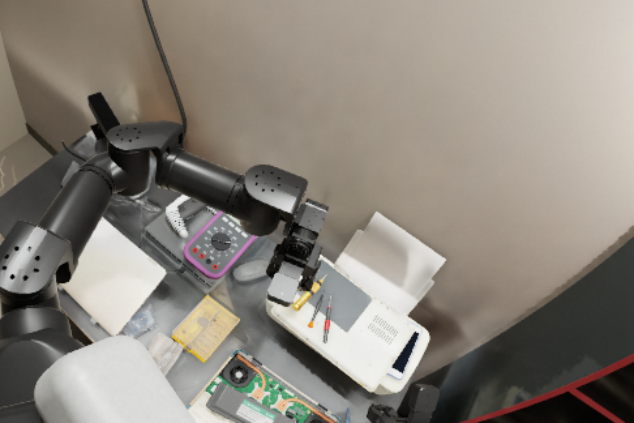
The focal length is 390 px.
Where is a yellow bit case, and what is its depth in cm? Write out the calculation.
Pixel: (210, 320)
Edges: (188, 314), (221, 342)
Size in pixels = √((221 − 188)² + (342 − 314)²) = 43 px
Physical size ≈ 11.4 cm
Distance = focal length × physical size / size in pixels = 390 × 11.4 / 43 = 103.4 cm
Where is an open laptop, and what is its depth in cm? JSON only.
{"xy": [241, 368], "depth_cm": 95.0}
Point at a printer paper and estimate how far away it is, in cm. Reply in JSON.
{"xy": [378, 268], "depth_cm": 99.0}
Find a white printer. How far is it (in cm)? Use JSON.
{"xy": [390, 388], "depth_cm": 87.9}
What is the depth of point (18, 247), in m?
0.428
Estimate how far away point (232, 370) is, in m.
0.943
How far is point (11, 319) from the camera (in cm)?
39.5
